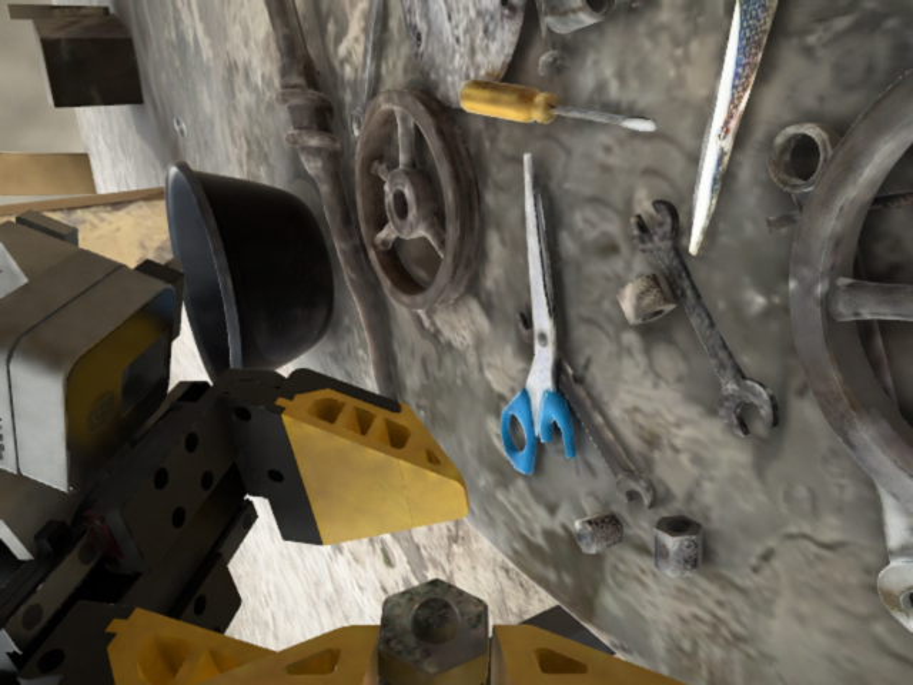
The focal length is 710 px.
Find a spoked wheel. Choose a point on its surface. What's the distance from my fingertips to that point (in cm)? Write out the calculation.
Where the fingertips would meet: pixel (434, 655), depth ≈ 9.3 cm
Spoked wheel: pixel (460, 193), depth ≈ 43.3 cm
Forward = object depth - fingertip depth = 43.3 - 9.3 = 34.0 cm
Right of the fingertips ≈ 0.5 cm
Down from the fingertips ≈ -13.1 cm
Straight-line distance = √(forward² + right² + down²) = √(34.0² + 0.5² + (-13.1)²) = 36.4 cm
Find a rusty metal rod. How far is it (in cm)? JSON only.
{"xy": [324, 166], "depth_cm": 58.1}
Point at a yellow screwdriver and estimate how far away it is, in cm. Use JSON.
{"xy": [534, 109], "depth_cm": 34.5}
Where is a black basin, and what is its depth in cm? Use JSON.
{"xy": [251, 318], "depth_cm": 61.5}
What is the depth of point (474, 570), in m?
1.681
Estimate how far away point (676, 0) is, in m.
0.279
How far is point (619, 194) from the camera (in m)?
0.330
